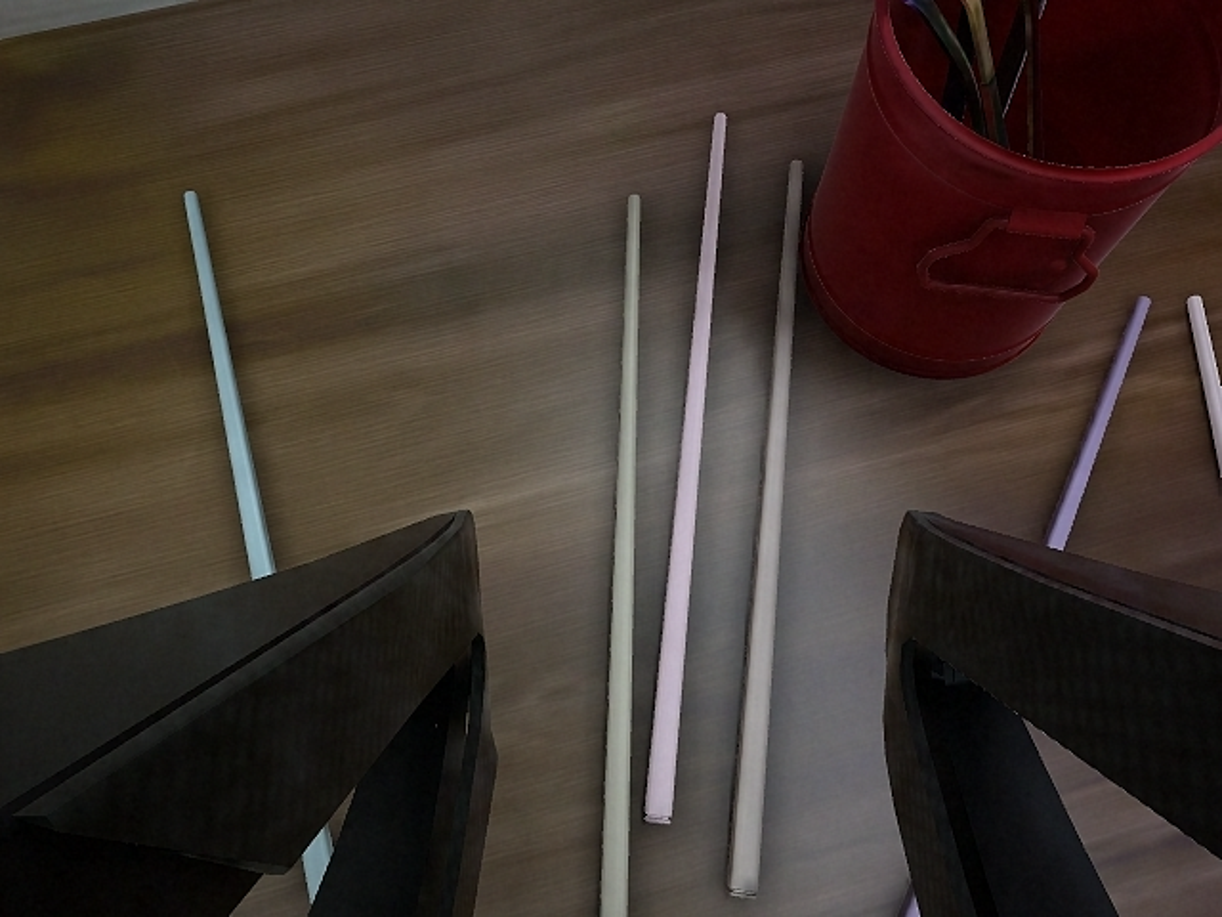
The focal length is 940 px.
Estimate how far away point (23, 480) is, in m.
0.29
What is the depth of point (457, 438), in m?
0.30
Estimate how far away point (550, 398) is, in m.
0.30
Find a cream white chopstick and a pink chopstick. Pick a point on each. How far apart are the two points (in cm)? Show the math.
Cream white chopstick: at (1215, 411), depth ≈ 30.0 cm
Pink chopstick: at (674, 625), depth ≈ 27.3 cm
Difference in the image plane ≈ 18.6 cm
Depth difference = 30.0 - 27.3 = 2.7 cm
Total distance = sqrt(difference in the image plane^2 + depth difference^2) = sqrt(18.6^2 + 2.7^2) = 18.8 cm
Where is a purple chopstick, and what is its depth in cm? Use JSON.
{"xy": [1081, 459], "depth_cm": 29.3}
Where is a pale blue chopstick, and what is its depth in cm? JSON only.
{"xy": [251, 511], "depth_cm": 28.2}
